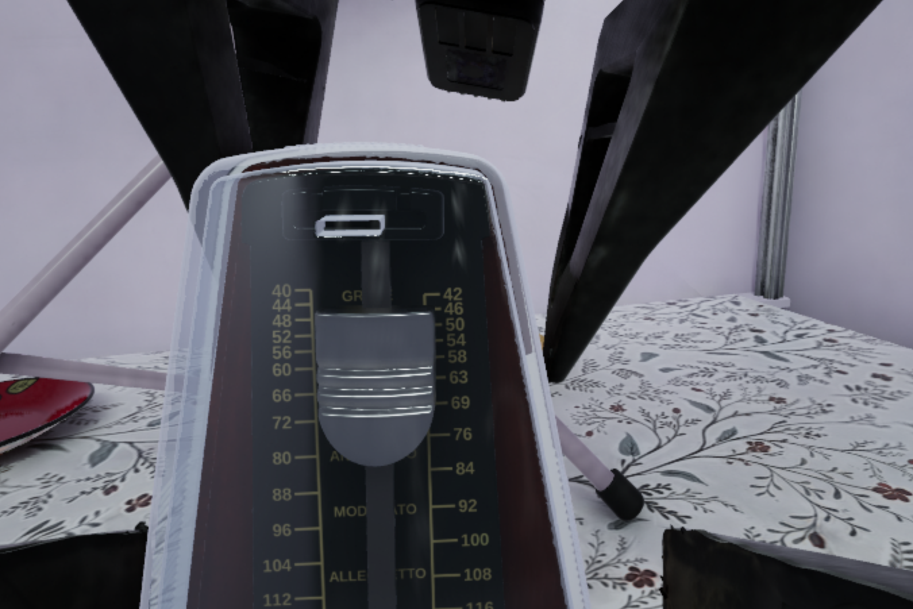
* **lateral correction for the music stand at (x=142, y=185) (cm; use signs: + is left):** +17.5
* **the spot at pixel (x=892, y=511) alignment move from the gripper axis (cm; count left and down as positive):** -24.2, +9.1
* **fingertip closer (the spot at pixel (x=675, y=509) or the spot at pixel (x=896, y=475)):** spot at pixel (x=675, y=509)
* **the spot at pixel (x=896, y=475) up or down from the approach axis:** down
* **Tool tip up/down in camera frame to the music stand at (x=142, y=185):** up
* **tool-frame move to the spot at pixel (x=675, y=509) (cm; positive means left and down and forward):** -12.1, +9.3, +21.9
